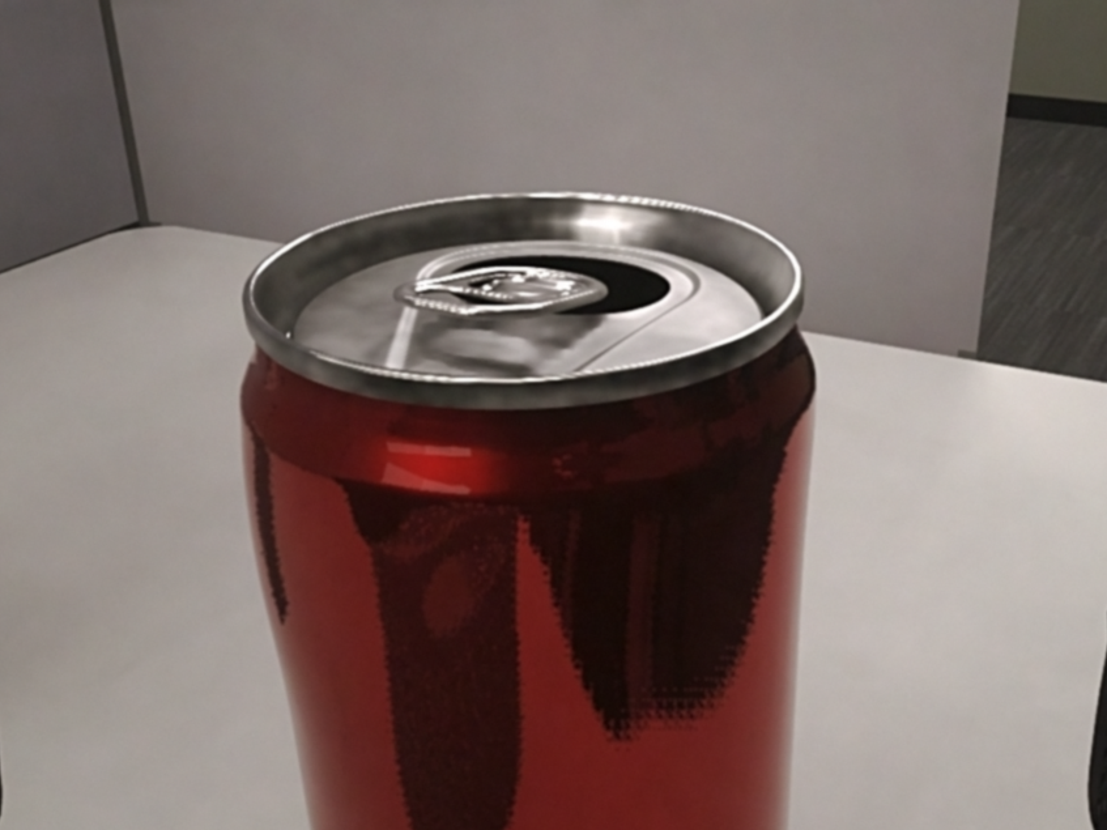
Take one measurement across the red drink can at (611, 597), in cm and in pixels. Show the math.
True span: about 5.3 cm
Edge pixels: (262, 597), (800, 597)
Apparent span = 800 - 262 = 538 px
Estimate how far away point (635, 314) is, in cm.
13.2
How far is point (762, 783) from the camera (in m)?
0.141
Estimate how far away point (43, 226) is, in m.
0.589
